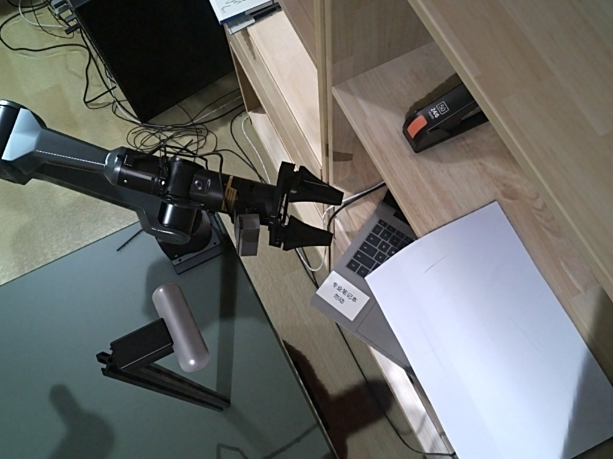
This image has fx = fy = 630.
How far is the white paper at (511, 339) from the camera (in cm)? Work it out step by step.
Actual size ≈ 19.4 cm
Edges: (422, 387), (565, 311)
Size in pixels = √((565 - 422)² + (387 - 311)²) = 162 px
Distance from the camera = focal length · actual size / size in pixels = 630 · 19.4 / 162 = 75.4 cm
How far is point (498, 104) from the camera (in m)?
0.46
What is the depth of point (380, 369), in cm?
182.2
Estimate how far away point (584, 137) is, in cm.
44.8
